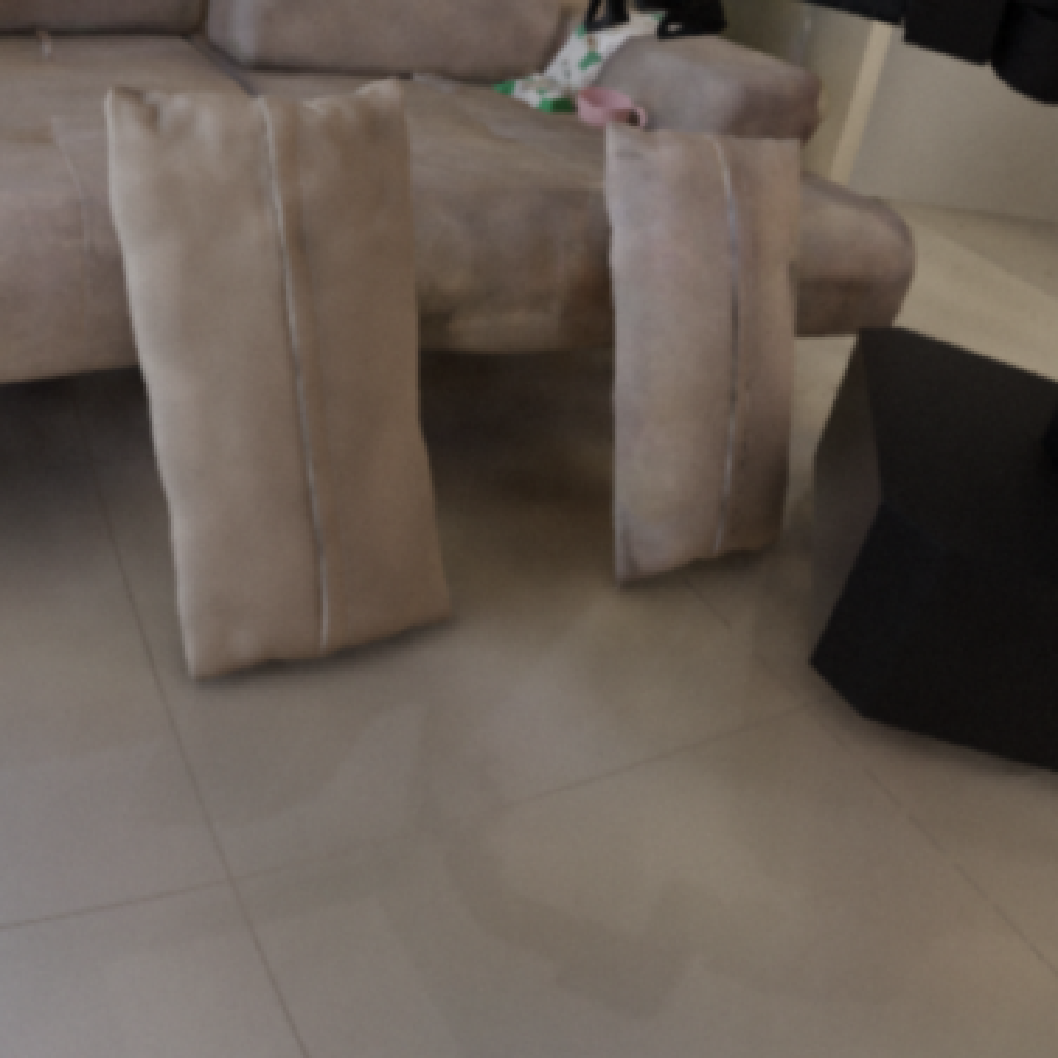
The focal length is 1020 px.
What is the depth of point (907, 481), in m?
0.94
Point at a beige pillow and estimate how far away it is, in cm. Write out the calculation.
Location: (680, 388)
Opposite edges: (704, 131), (704, 557)
Apparent size = 557 - 131 = 426 px
Actual size ≈ 47.4 cm
Distance from the camera = focal length × actual size / apparent size = 1020 × 47.4 / 426 = 113.5 cm
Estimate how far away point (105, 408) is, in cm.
124.1
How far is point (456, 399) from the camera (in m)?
1.43
